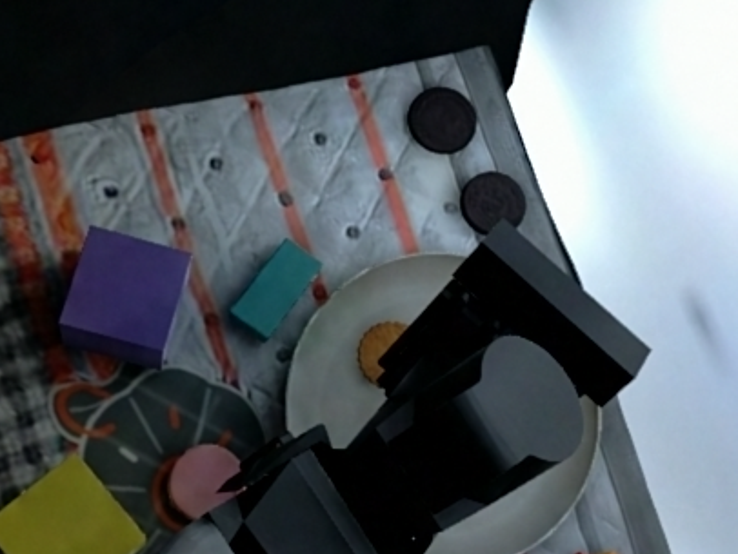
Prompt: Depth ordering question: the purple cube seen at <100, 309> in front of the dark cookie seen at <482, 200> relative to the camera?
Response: yes

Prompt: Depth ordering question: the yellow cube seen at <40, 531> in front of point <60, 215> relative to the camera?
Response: yes

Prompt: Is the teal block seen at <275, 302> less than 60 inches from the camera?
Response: yes

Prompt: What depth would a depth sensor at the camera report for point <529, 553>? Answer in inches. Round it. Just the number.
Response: 31

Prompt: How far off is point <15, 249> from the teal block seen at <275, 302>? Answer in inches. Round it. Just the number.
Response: 6

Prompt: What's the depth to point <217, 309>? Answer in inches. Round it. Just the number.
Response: 31

